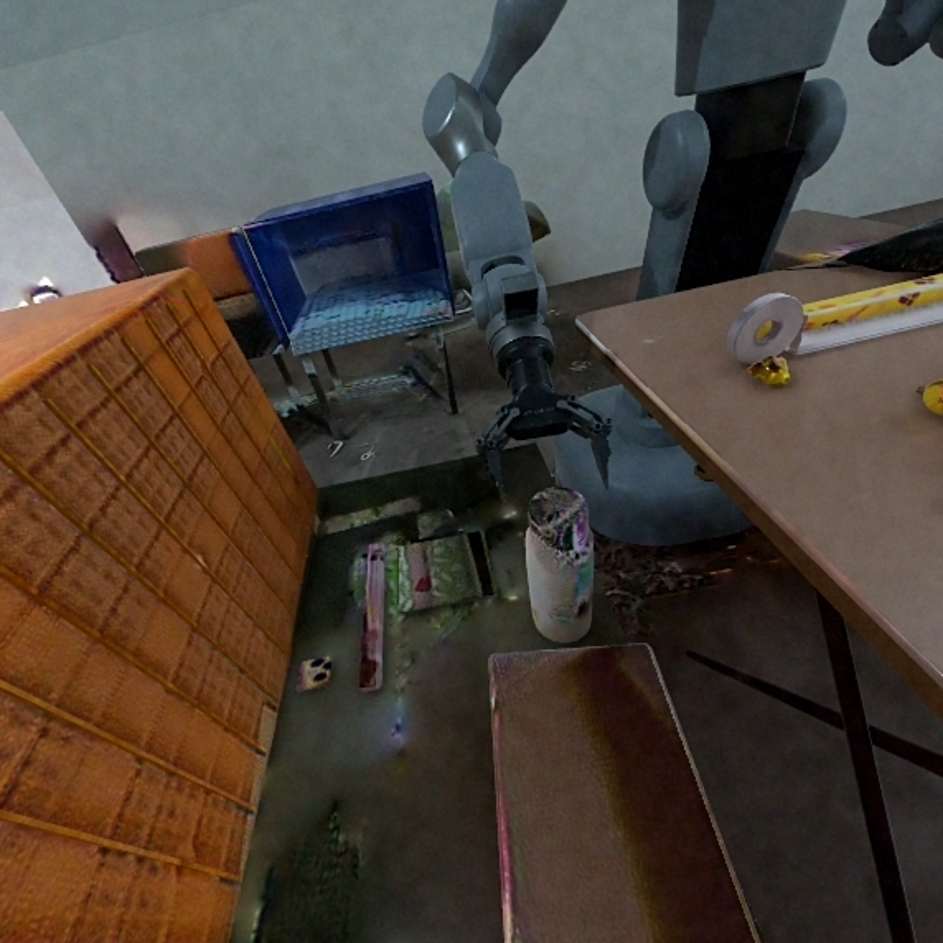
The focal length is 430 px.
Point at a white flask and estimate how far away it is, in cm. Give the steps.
Location: (571, 582)
Opposite edges: (525, 564), (593, 564)
Apparent span = 593 - 525 = 68 px
Physical span ≈ 6.8 cm
Distance = focal length × physical span / apparent span = 430 × 6.8 / 68 = 43.0 cm
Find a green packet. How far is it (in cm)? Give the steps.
Location: (421, 576)
Opposite edges: (397, 580), (489, 562)
Apparent span = √((489 - 397)² + (580 - 562)²) = 94 px
Physical span ≈ 13.4 cm
Distance = focal length × physical span / apparent span = 430 × 13.4 / 94 = 61.3 cm
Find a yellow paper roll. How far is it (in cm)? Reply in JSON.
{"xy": [900, 295], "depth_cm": 46.8}
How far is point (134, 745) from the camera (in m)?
0.32
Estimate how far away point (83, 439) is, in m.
0.33
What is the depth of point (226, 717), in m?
0.42
